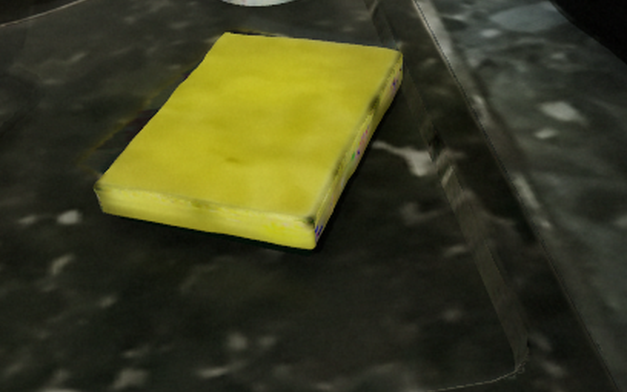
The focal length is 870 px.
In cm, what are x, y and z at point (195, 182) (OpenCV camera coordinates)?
(-4.1, -0.5, 30.1)

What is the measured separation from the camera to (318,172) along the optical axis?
30.1 cm

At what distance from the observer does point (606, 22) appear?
36.0 cm

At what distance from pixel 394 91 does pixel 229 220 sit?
4.05 inches

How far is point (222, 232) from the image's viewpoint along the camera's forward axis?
0.977ft

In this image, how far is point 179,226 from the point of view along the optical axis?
30.8cm

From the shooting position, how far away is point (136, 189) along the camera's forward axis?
0.983 feet

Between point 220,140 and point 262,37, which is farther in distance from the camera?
point 262,37

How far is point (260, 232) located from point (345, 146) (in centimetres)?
4.7

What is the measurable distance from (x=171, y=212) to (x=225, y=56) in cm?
9.6

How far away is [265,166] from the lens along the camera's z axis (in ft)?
1.004

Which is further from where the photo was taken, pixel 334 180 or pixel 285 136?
pixel 285 136

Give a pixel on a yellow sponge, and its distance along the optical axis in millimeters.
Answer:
[265, 114], 333 millimeters

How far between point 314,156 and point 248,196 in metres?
0.031

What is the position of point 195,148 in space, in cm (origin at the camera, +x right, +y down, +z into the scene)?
(-4.3, -1.8, 31.8)

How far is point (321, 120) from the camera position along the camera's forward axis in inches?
12.84

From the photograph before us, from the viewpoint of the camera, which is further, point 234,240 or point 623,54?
point 623,54

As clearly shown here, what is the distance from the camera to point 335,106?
1.096ft
